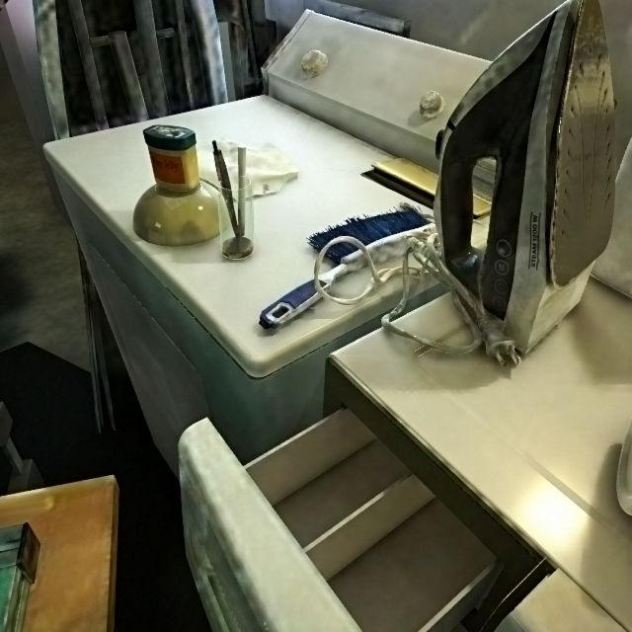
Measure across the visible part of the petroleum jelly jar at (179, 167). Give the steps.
Physical size ≈ 6.1 cm
Opposite edges: (152, 168), (198, 167)
Size in the image = √((198 - 152)² + (168 - 167)²) = 46 px
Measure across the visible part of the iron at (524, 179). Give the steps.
Physical size ≈ 24.8 cm
Opposite edges: (524, 32), (524, 353)
Size in the image = 353 - 32 = 321 px
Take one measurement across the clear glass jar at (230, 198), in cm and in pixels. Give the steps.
Physical size ≈ 4.2 cm
Opposite edges: (218, 200), (252, 197)
Size in the image = √((252 - 218)² + (200 - 197)²) = 34 px
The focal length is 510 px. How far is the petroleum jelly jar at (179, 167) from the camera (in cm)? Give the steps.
Depth = focal length × physical size / size in the image = 510 × 6.1 / 46 = 67.6 cm
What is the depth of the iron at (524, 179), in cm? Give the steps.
Depth = focal length × physical size / size in the image = 510 × 24.8 / 321 = 39.4 cm
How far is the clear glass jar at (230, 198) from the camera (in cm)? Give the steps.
Depth = focal length × physical size / size in the image = 510 × 4.2 / 34 = 63.0 cm
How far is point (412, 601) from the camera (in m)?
0.403
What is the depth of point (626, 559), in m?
0.310
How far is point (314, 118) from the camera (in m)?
1.066
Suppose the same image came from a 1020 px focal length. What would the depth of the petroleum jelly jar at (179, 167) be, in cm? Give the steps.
Depth = focal length × physical size / size in the image = 1020 × 6.1 / 46 = 135.3 cm
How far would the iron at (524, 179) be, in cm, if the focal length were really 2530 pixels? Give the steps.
Depth = focal length × physical size / size in the image = 2530 × 24.8 / 321 = 195.5 cm
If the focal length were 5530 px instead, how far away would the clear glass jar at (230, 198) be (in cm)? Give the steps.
Depth = focal length × physical size / size in the image = 5530 × 4.2 / 34 = 683.1 cm
